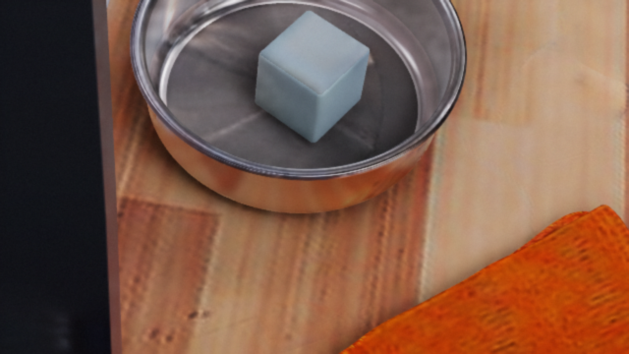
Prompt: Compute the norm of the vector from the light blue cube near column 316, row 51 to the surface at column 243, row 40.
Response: 4.2cm.

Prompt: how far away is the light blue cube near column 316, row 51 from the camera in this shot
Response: 39.5cm.

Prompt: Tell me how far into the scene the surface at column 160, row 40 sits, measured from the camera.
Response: 41.9cm.

